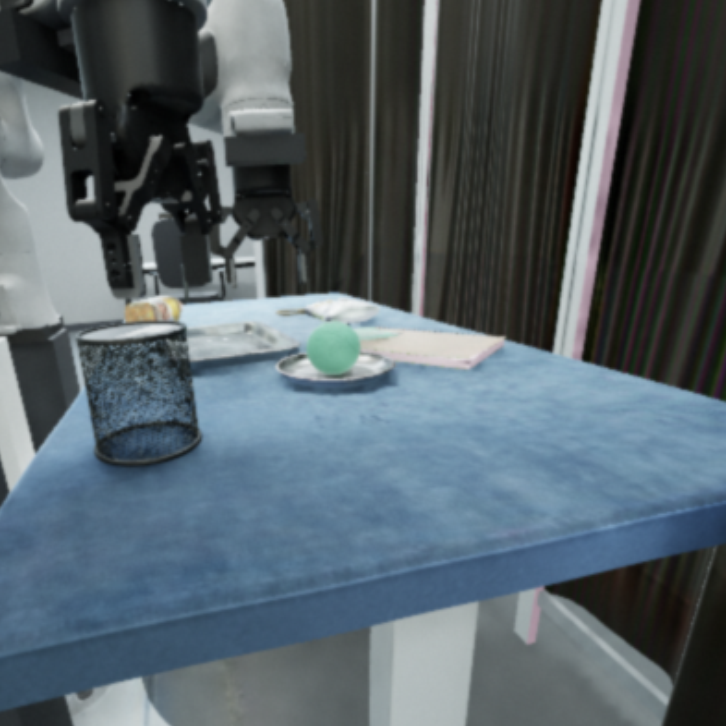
Tell me the distance from the viewpoint to the mesh holder at (132, 340). Measure in centimetres.
30.8 centimeters
Less than 100 centimeters between the lens and the green ball at (327, 344)?
Yes
The notebook at (440, 355) from the dish at (305, 374), distance, in centimetres?
16.5 centimeters
Report the depth value at the dish at (305, 374). Measure in centimetres.
57.3 centimeters
